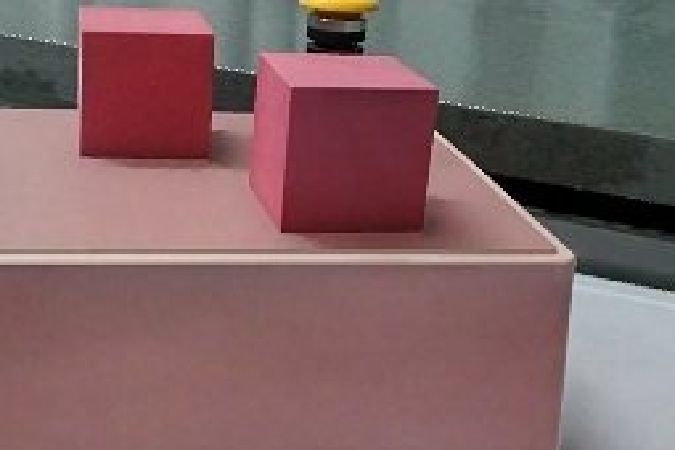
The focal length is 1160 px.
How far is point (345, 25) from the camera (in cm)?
54.9
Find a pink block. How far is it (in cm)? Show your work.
Pixel: (138, 109)
Edges: (79, 82), (214, 82)
Span in pixels = 214 − 79 = 135 px
Actual span ≈ 6.1 cm
Distance = focal length × actual span ÷ span in pixels = 1160 × 6.1 ÷ 135 = 52.4 cm
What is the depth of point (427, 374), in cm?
45.4
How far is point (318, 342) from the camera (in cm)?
44.3
